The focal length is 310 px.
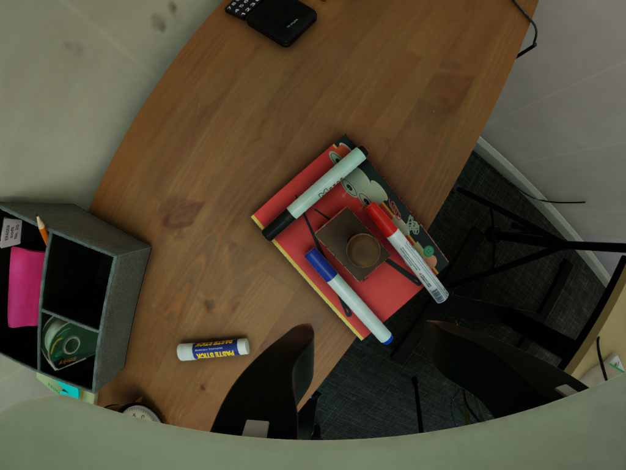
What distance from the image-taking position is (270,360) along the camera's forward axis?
0.317 feet

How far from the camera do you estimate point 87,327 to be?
0.244 metres

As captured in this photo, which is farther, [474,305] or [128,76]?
[474,305]

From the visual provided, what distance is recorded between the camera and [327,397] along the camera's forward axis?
44.20 inches

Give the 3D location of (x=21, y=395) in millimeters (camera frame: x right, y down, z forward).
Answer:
(-530, 291, 320)

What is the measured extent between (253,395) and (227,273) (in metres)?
0.261

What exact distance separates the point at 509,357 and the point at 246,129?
0.308 metres

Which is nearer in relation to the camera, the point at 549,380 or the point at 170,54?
the point at 549,380

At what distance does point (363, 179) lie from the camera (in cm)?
30.4

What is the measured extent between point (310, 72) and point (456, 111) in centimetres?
17.4

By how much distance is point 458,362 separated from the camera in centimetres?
11.2

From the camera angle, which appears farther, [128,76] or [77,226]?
[128,76]

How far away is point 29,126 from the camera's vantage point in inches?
7.49

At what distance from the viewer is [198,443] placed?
0.140ft

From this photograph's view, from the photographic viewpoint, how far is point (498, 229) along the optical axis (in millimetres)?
866

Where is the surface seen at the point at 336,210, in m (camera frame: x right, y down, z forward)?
(0.024, -0.025, 0.308)

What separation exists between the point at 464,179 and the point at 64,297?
1208 millimetres

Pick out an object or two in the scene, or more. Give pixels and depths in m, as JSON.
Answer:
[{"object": "wooden stamp", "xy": [348, 249], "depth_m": 0.237}, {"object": "black case", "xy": [267, 21], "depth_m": 0.289}, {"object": "marker", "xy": [403, 245], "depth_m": 0.295}, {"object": "glue stick", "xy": [243, 347], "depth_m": 0.311}]
